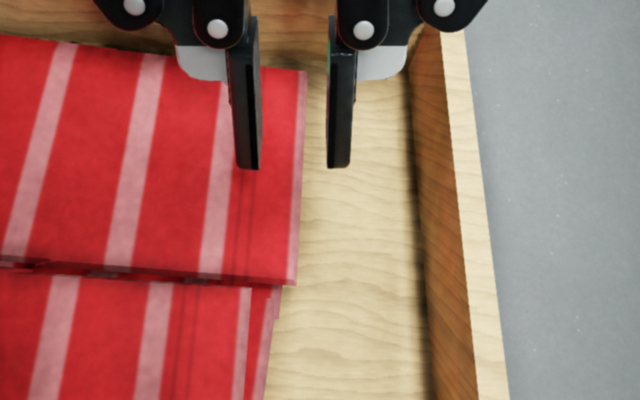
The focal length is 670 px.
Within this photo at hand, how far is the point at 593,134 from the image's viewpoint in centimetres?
24.9

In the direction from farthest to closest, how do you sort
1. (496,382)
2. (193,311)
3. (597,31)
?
(597,31), (193,311), (496,382)

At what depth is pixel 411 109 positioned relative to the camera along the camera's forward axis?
0.237 m

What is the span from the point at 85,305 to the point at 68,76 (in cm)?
7.6

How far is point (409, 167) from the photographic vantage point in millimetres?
227

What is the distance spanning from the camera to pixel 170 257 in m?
0.192

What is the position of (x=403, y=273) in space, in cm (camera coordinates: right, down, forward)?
(2.6, 2.3, 21.0)

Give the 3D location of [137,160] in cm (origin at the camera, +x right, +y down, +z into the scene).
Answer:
(-5.6, -1.2, 20.4)

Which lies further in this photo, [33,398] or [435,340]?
[435,340]

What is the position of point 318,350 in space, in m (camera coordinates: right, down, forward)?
(0.000, 0.044, 0.196)

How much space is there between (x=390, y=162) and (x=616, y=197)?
0.084 m

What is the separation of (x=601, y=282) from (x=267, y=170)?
0.118m

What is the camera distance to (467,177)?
18.7cm

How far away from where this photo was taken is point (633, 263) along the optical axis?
0.750ft

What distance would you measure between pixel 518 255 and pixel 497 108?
2.28 inches

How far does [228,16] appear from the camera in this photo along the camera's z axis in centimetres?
15.3

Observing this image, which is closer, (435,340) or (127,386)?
(127,386)

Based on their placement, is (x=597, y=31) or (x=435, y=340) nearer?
(x=435, y=340)

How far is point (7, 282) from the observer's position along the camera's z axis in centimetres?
18.3

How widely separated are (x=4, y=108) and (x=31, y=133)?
0.040ft

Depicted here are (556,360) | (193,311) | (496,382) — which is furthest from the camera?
(556,360)

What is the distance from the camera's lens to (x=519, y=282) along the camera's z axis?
220 millimetres

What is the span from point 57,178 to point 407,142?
0.374 feet
